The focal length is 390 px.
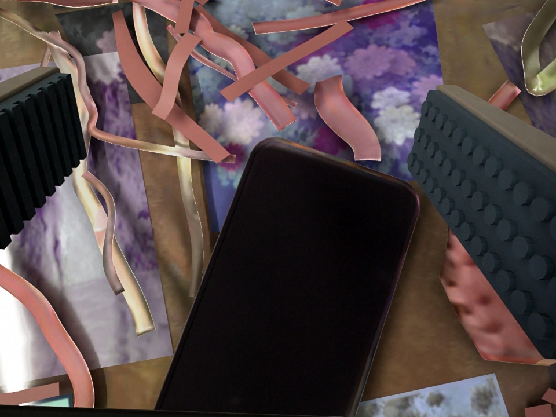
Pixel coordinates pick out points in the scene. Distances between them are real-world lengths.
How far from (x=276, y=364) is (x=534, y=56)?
0.194m

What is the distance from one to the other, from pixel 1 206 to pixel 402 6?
0.693 feet

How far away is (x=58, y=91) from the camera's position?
0.076 m

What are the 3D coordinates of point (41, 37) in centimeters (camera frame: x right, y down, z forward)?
(-11.6, -8.4, 18.7)

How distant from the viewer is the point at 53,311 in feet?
0.576

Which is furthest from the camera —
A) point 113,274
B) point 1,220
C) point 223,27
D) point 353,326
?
point 223,27

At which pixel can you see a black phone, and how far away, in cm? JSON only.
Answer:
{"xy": [298, 300], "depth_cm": 17.1}

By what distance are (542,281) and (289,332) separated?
12.8 cm

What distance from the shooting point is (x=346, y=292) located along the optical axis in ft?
0.564

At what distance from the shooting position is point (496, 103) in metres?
0.201

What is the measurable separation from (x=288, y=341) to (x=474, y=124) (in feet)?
0.411

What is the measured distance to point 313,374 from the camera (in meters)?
0.167

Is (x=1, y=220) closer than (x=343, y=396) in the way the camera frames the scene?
Yes

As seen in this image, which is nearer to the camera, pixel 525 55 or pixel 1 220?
pixel 1 220

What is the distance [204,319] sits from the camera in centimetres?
16.8

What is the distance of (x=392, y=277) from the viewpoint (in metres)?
0.174

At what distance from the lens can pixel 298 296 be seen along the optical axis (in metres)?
0.171

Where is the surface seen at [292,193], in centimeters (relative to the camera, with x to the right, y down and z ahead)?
(0.6, -0.7, 17.7)

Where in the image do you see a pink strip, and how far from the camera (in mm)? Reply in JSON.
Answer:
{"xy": [40, 307], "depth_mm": 175}
